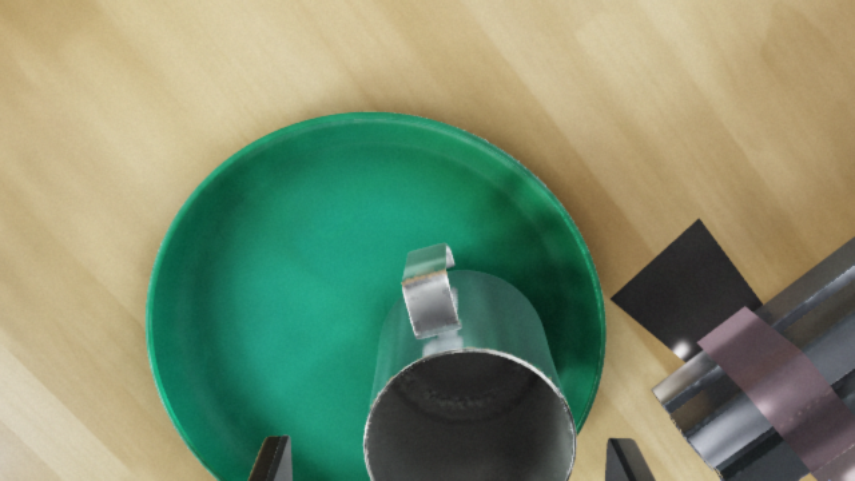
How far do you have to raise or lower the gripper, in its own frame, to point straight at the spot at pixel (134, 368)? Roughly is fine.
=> Down 2 centimeters
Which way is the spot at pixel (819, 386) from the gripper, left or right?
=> Right
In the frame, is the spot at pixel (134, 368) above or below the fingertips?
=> Above
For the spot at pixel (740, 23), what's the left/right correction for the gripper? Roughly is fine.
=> Right 12 centimeters
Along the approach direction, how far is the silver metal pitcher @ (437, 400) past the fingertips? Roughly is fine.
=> 9 centimeters
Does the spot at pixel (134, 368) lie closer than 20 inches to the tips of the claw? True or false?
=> True
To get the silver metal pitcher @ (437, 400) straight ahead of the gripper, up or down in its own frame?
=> Down
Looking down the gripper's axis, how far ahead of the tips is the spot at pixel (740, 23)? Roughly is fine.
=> 10 centimeters
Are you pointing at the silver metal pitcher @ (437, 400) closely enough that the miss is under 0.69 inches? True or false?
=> False
